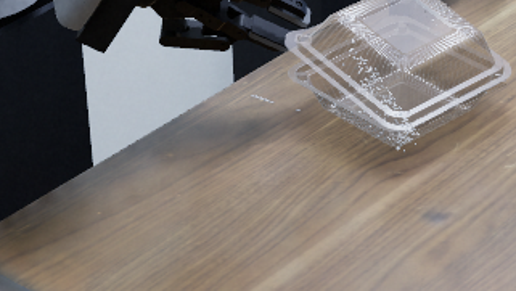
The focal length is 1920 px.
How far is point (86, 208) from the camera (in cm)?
152.3
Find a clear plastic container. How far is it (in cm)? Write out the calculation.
Pixel: (413, 37)
Edge pixels: (320, 104), (469, 22)
Span in pixels = sqrt((469 - 320)^2 + (104 - 22)^2) = 170 px
True span ≈ 14.4 cm
Distance from the camera = focal length * true span / span in pixels = 1920 * 14.4 / 170 = 162.6 cm
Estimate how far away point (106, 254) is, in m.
1.468
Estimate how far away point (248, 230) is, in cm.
149.1
